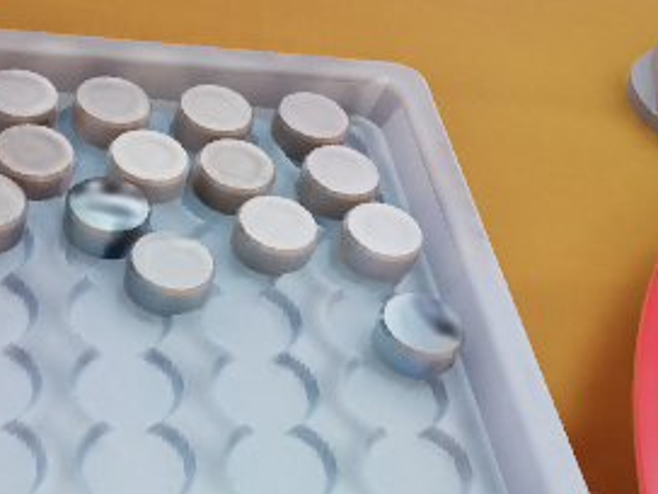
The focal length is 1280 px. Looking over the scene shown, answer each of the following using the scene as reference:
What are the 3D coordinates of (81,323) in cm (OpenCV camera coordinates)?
(-3.0, 0.9, 15.3)

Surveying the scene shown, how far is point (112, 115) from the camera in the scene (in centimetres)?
17.4

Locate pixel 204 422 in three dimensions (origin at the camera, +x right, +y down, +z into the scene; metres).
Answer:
(-0.014, 0.020, 0.145)

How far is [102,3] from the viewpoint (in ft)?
0.76

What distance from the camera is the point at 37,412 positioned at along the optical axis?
139 millimetres

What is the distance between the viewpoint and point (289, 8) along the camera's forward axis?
24.5 cm

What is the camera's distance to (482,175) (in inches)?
8.75

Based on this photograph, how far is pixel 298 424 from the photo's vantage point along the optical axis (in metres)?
0.15

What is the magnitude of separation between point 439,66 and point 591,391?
0.08 m

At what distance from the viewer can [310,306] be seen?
0.16 m

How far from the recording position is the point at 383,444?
5.97 inches

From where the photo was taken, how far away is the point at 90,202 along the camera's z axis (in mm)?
161

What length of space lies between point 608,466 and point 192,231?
0.07 meters

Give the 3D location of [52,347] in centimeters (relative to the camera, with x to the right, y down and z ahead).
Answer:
(-3.2, 1.2, 14.7)

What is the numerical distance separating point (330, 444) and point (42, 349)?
35 mm
